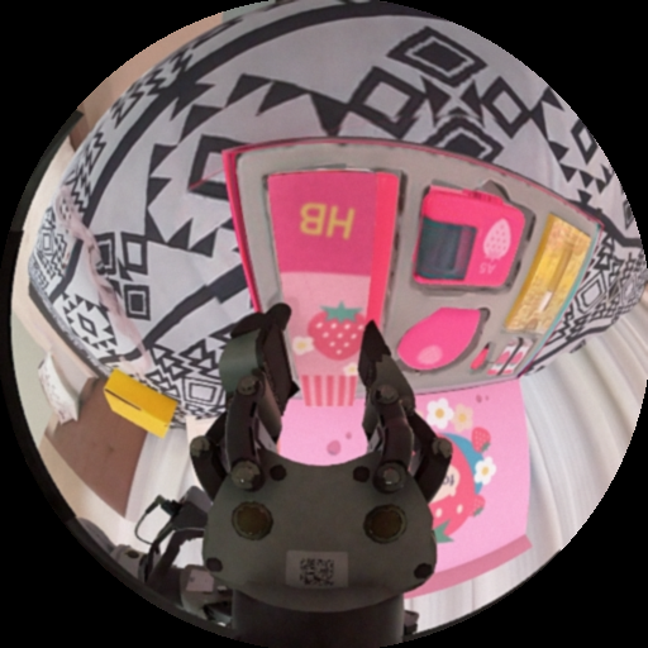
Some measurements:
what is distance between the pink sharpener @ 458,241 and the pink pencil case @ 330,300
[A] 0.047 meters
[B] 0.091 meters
B
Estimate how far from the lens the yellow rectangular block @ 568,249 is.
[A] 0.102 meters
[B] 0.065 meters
A
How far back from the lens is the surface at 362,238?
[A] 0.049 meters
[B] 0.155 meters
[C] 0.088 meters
C
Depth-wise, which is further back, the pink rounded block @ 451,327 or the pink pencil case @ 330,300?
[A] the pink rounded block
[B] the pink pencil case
A
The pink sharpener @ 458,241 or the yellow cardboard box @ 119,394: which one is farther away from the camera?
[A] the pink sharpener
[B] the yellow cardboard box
B
